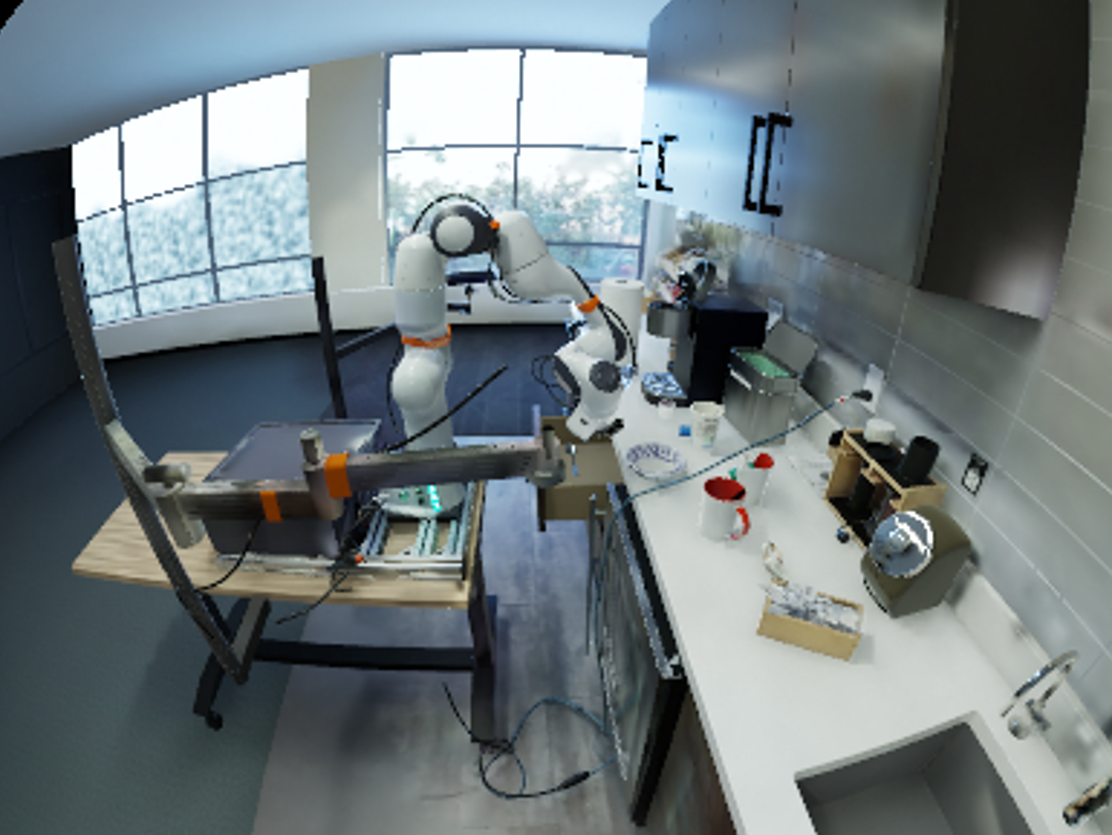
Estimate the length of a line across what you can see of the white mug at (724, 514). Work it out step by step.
Actual span ≈ 13.2 cm
Opposite edges: (724, 476), (724, 539)
Apparent span = 539 - 476 = 63 px
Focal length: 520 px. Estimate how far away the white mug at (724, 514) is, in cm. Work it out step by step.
Depth = focal length · actual span / apparent span = 520 · 13.2 / 63 = 109.0 cm
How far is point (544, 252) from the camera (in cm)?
96.6
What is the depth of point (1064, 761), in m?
0.559
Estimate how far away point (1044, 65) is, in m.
0.426
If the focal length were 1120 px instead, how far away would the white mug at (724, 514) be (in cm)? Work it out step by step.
Depth = focal length · actual span / apparent span = 1120 · 13.2 / 63 = 234.7 cm
